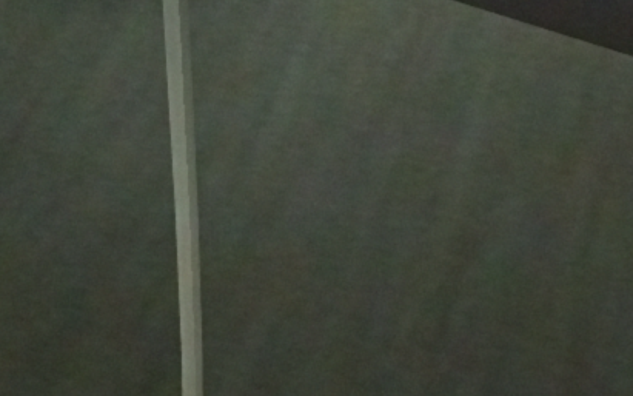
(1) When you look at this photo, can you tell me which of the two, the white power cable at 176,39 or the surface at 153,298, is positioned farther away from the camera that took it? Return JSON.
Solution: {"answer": "surface at 153,298"}
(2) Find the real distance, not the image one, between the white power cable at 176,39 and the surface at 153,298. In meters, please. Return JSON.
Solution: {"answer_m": 0.72}
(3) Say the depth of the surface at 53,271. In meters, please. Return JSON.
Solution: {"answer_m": 1.25}
